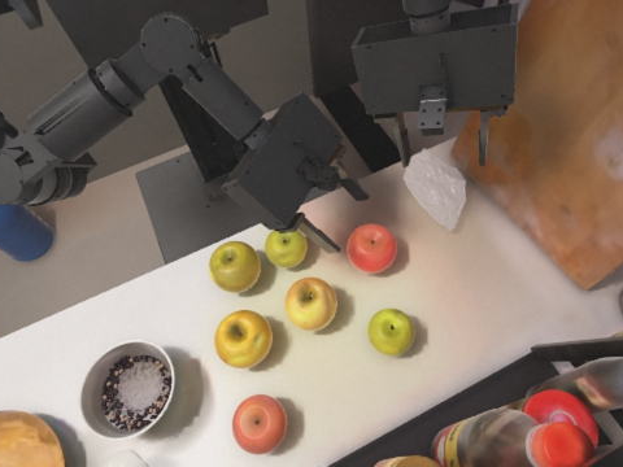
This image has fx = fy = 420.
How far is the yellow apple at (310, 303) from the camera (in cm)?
59.8
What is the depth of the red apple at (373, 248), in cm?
63.0
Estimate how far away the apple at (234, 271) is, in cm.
63.4
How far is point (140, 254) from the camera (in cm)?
160.7
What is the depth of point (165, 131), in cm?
175.7
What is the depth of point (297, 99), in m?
0.526
